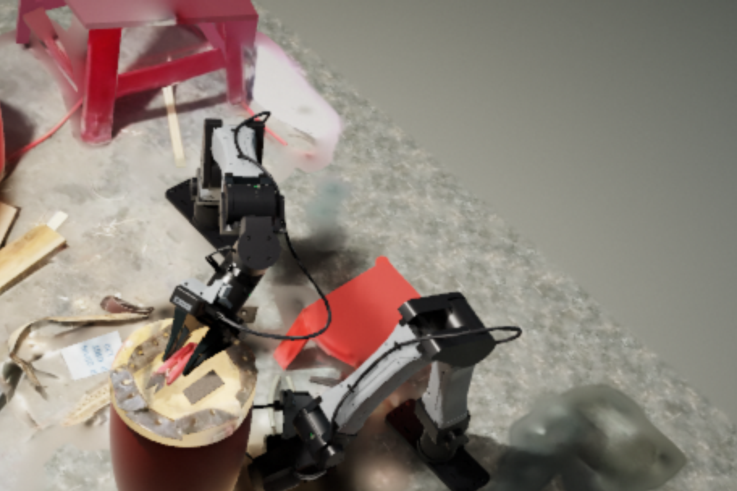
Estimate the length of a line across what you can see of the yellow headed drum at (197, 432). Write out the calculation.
True size ≈ 19.5 cm
Edge pixels: (108, 421), (248, 439)
Apparent size = √((248 − 108)² + (439 − 421)²) = 141 px
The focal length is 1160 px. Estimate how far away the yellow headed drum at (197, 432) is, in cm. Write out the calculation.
Depth = focal length × true size ÷ apparent size = 1160 × 19.5 ÷ 141 = 160.4 cm
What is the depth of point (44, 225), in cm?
209.9
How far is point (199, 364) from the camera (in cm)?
157.2
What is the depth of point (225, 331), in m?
1.579
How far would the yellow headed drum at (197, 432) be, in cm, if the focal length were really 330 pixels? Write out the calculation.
Depth = focal length × true size ÷ apparent size = 330 × 19.5 ÷ 141 = 45.6 cm
